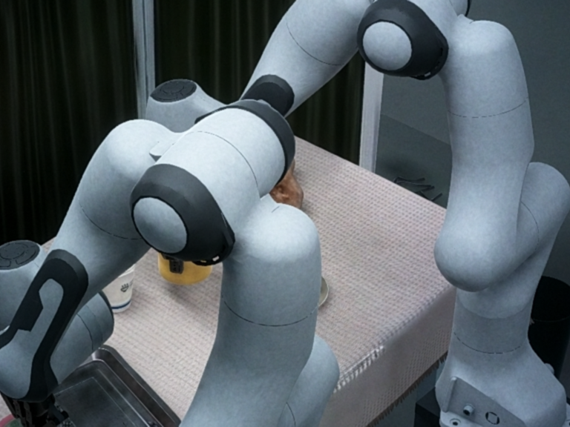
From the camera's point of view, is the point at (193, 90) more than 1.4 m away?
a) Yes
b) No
a
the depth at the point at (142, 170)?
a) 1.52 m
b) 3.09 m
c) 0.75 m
a
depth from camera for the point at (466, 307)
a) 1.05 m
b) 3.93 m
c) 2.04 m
c
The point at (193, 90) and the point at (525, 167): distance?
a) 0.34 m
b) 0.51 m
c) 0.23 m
b
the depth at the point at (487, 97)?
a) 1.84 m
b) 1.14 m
a
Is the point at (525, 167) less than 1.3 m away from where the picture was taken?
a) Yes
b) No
b
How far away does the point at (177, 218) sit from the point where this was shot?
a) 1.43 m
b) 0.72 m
a
